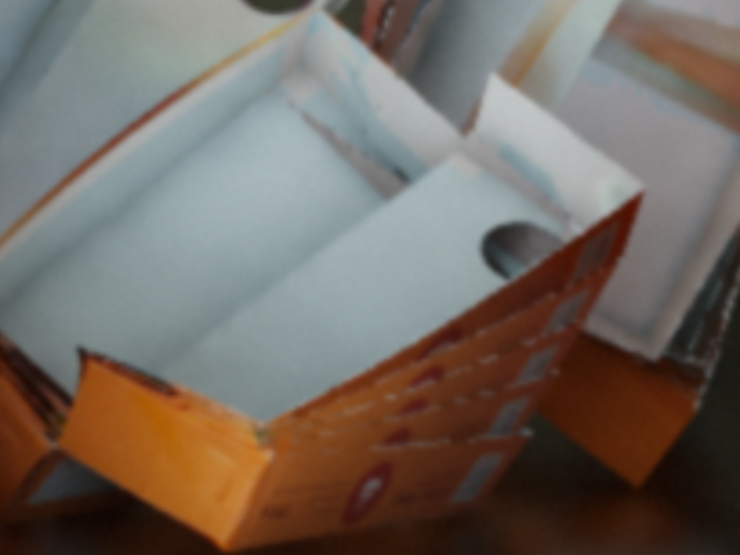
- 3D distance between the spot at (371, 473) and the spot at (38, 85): 0.37m
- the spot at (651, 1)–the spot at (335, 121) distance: 0.15m
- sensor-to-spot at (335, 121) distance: 3.67m
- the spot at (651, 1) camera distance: 3.68m
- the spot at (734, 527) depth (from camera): 3.67m
